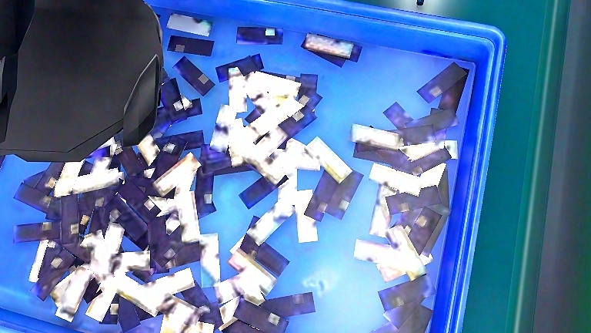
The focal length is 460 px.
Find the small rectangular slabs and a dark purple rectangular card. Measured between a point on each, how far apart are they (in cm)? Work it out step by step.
Small rectangular slabs: pixel (437, 184), depth ≈ 29.5 cm
Dark purple rectangular card: pixel (41, 287), depth ≈ 30.0 cm
Offset in the image plane ≈ 26.5 cm
Depth offset = 30.0 - 29.5 = 0.5 cm
Total distance = √(offset in the image plane² + depth offset²) = √(26.5² + 0.5²) = 26.5 cm
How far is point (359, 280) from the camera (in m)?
0.29
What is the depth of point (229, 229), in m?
0.30
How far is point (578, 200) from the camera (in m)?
0.32
